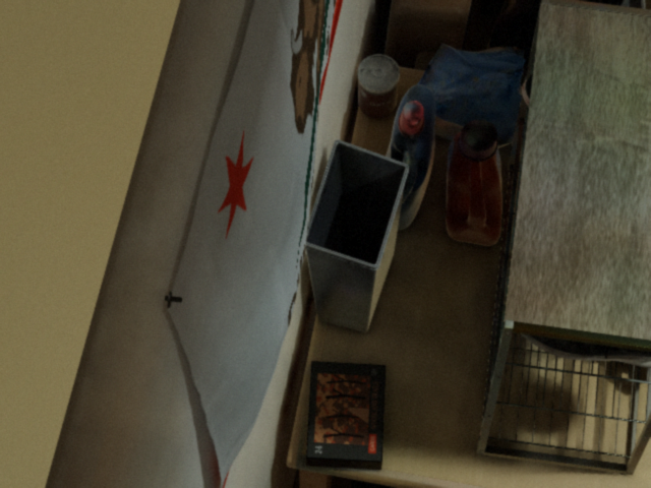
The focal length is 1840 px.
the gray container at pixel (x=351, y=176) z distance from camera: 11 feet.
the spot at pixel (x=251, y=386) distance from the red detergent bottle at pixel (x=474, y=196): 4 feet.
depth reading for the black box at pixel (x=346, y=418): 11 feet.
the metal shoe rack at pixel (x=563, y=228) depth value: 10 feet.
